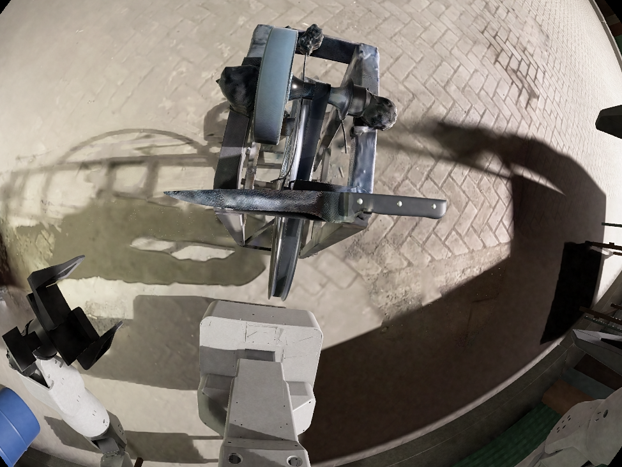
Distance of the surface at 432,213 from the lens, in millimetres? roughly 242 millimeters
What's the distance from my viewpoint to the pedal-powered wheeled machine seen at 252,107, in millimetres? roughly 225 millimeters
Depth estimate for the surface at 344,88, please. Report lengths in millimetres. roughly 219 millimeters
Which object, the surface at 366,91 or the surface at 288,359, has more distance to the camera? the surface at 288,359
Which of the surface at 347,204 and the surface at 315,51 is the camera farther from? the surface at 315,51
What is the depth value of the surface at 53,274, in millimetres? roughly 195 millimeters
In the actual world, the pedal-powered wheeled machine seen at 252,107 is how far from the surface at 53,274, in millimetres? roughly 297 millimeters
